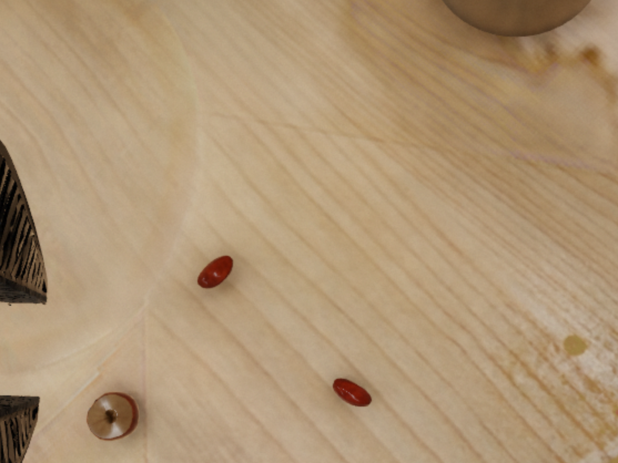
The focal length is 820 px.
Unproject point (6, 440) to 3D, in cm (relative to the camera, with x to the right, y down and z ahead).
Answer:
(-6.0, 4.2, 16.5)

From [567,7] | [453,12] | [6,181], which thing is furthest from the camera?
[453,12]

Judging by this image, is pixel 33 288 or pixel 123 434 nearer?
pixel 33 288

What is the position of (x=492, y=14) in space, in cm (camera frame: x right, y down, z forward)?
(5.1, -6.1, 23.0)

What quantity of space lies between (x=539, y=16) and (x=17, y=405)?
0.545ft

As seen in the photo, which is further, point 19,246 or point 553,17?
point 553,17

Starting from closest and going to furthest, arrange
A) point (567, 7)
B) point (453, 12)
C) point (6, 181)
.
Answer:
1. point (6, 181)
2. point (567, 7)
3. point (453, 12)

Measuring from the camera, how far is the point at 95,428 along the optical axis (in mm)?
234

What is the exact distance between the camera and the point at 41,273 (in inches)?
7.35

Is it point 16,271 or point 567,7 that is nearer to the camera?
point 16,271

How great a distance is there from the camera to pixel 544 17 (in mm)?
228

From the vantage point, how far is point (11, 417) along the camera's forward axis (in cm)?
16.8

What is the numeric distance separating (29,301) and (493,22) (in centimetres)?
14.7

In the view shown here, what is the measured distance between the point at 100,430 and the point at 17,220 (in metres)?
0.088

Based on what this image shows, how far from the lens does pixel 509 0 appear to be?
0.216 m

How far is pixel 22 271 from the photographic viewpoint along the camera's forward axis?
174 mm

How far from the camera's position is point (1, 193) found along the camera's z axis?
0.159m

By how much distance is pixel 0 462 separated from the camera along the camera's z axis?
0.163m

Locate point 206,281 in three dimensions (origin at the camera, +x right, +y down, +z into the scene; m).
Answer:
(-0.030, 0.015, 0.240)

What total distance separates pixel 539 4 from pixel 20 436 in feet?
0.543

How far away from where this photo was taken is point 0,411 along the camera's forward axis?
16.1cm
